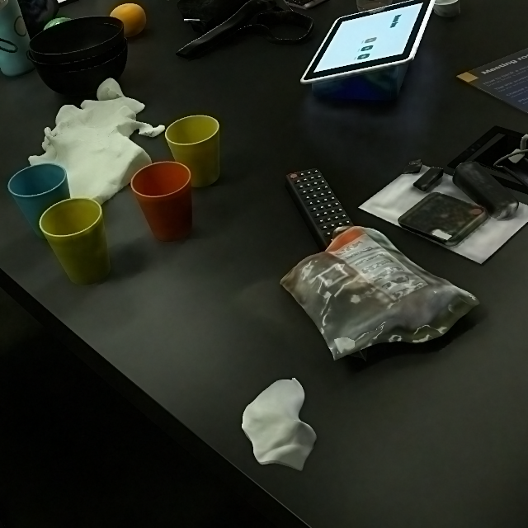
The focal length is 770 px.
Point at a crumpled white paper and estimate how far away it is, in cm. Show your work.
Position in the image: (275, 426)
Opposite edges: (247, 437), (302, 422)
Size in the image = √((302 − 247)² + (437 − 422)²) = 57 px
Actual size ≈ 5.9 cm
Distance from the camera = focal length × actual size ÷ size in the image = 770 × 5.9 ÷ 57 = 79.7 cm
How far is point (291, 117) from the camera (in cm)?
125.5
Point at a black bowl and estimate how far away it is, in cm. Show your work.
Position in the image: (106, 70)
Opposite edges: (49, 87), (126, 59)
Size in the image = √((126 − 49)² + (87 − 59)²) = 82 px
Actual size ≈ 14.7 cm
Distance from the camera = focal length × actual size ÷ size in the image = 770 × 14.7 ÷ 82 = 138.0 cm
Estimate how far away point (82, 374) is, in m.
1.878
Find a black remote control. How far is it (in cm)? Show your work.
Position in the image: (312, 182)
Opposite edges: (301, 215), (335, 196)
Size in the image = √((335 − 301)² + (215 − 196)²) = 39 px
Actual size ≈ 5.3 cm
Distance from the camera = focal length × actual size ÷ size in the image = 770 × 5.3 ÷ 39 = 104.6 cm
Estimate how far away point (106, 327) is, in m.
0.923
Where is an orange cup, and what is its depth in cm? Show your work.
Position in the image: (169, 195)
Opposite edges: (160, 161), (162, 240)
Size in the image = √((162 − 160)² + (240 − 161)²) = 79 px
Actual size ≈ 10.6 cm
Distance from the camera = focal length × actual size ÷ size in the image = 770 × 10.6 ÷ 79 = 103.3 cm
